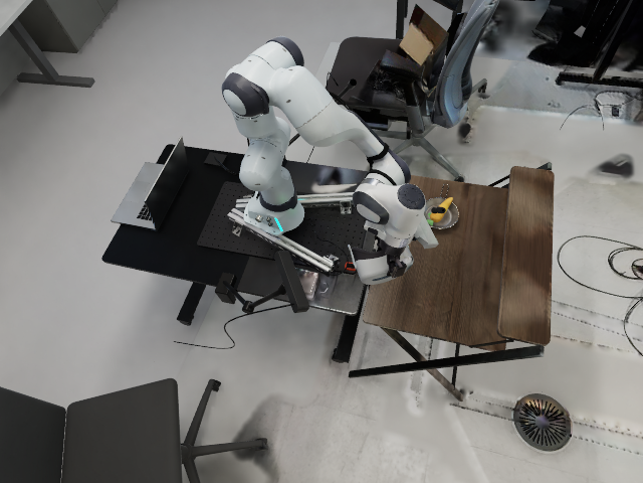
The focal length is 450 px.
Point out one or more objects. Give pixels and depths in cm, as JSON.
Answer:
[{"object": "laptop", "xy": [155, 198], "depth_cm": 162.7}, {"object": "silver pan", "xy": [451, 211], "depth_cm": 164.1}]

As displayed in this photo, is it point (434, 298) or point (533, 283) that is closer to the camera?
point (533, 283)

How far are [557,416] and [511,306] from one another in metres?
0.918

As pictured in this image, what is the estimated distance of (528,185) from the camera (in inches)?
59.66

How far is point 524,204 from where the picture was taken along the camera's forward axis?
1479 millimetres

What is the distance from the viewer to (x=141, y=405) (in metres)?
1.642

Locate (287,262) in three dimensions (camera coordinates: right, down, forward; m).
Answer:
(-0.086, 0.053, 1.153)

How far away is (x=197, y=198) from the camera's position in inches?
71.20

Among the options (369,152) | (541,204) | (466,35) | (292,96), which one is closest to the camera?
(292,96)

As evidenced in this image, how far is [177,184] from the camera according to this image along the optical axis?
1803mm

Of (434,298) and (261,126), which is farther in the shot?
(434,298)

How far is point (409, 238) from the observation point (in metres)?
1.152

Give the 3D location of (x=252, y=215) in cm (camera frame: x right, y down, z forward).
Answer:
(-24.8, -9.2, 161.8)

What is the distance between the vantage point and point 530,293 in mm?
1322

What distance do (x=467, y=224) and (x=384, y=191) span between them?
656 mm

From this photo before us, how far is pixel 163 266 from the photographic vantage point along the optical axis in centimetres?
166.2

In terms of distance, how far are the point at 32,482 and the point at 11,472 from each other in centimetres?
10.3

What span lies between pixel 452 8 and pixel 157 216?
5.433 feet
